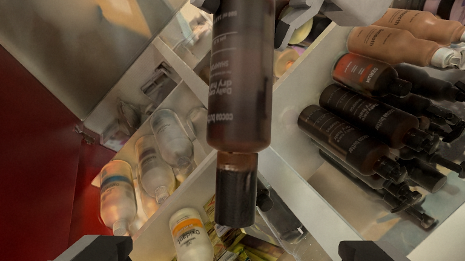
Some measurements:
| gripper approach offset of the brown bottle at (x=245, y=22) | 7.0 cm. |
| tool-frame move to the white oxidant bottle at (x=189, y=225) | 8.5 cm to the left; 16.8 cm down; 38.0 cm forward. |
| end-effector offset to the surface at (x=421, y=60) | 28.9 cm to the right; 13.1 cm up; 31.0 cm forward. |
